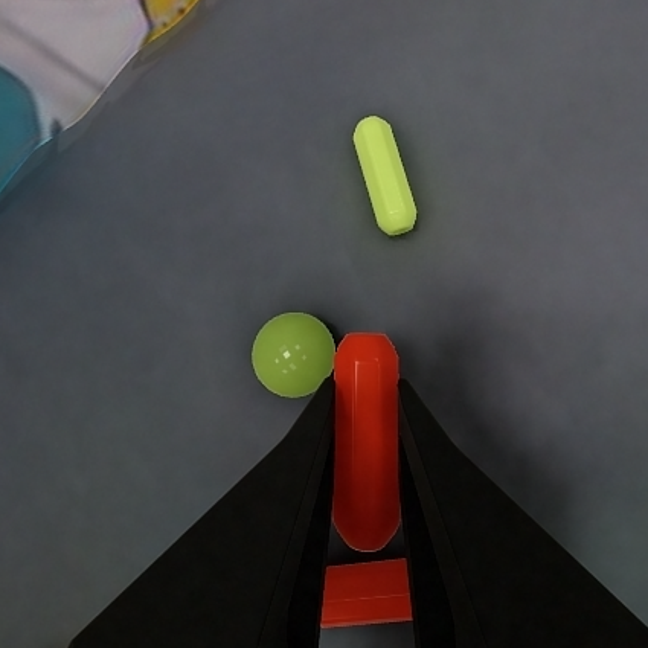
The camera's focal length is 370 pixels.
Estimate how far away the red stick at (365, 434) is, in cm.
9.2
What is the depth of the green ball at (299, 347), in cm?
14.4
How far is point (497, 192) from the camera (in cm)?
17.2
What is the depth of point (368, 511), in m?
0.09
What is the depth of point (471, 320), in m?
0.17
